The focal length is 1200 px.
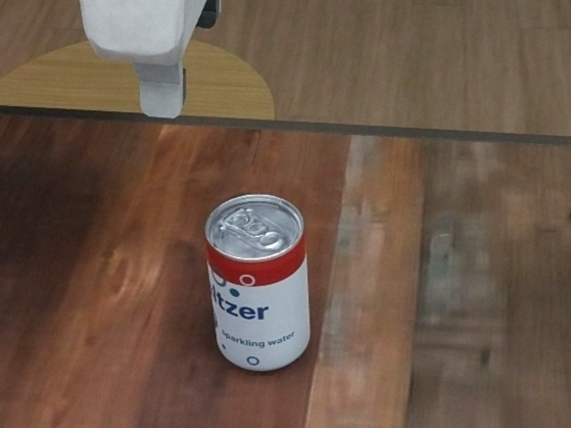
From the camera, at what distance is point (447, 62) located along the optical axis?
215.4 centimetres

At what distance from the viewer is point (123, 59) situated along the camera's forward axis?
468mm

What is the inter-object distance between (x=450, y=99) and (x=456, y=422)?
1475 mm

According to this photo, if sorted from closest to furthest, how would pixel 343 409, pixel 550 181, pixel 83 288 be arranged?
pixel 343 409 < pixel 83 288 < pixel 550 181

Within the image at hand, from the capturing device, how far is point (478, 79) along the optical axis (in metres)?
2.111

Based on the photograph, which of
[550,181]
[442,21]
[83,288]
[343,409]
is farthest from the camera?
[442,21]

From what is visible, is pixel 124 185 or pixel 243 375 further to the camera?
pixel 124 185

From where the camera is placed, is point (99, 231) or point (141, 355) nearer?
point (141, 355)

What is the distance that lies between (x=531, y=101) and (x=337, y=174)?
1319mm

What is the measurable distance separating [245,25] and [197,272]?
5.227 feet

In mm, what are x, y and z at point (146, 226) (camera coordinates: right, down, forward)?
(-89, 8, 772)

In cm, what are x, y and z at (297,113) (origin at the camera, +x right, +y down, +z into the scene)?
(2.1, -17.1, 205.7)

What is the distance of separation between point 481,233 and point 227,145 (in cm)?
19.2

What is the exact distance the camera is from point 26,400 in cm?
66.5

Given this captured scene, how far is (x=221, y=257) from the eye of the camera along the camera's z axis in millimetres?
621

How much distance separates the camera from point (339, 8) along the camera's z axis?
2.310 metres

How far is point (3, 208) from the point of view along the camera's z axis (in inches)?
31.16

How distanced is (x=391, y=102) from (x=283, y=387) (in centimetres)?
144.7

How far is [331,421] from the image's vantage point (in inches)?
25.34

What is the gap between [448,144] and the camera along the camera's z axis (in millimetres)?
822

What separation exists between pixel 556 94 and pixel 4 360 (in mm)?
1541

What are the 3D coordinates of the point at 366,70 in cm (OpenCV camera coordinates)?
(14.4, -25.5, 214.6)

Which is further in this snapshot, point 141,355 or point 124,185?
point 124,185
